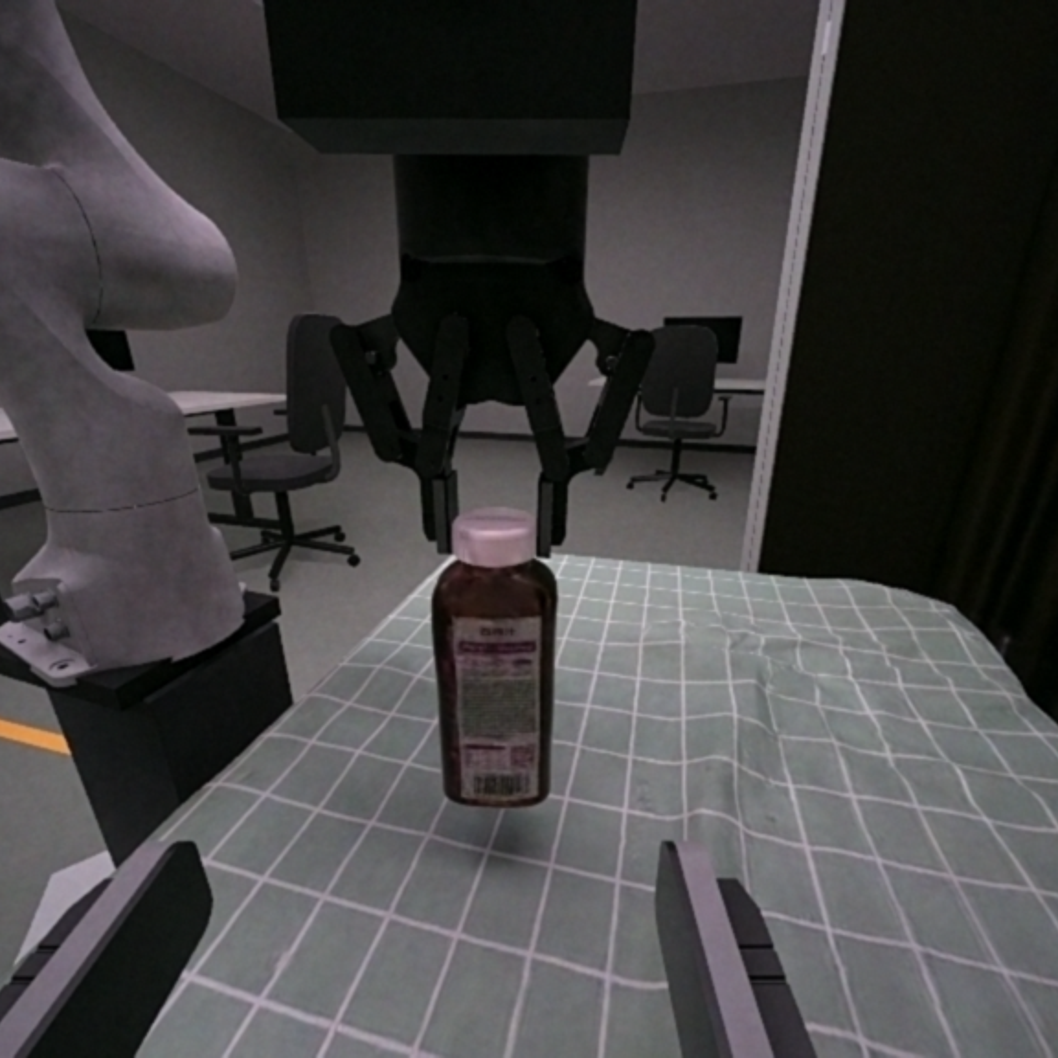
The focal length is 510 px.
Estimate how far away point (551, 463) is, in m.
0.224
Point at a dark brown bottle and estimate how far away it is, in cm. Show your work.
Pixel: (500, 754)
Edge pixels: (437, 683), (554, 683)
Span in the image = 554 − 437 = 117 px
Actual span ≈ 5.9 cm
Depth = focal length × actual span / span in the image = 510 × 5.9 / 117 = 25.7 cm
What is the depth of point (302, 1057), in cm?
21.5
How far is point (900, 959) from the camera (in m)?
0.249
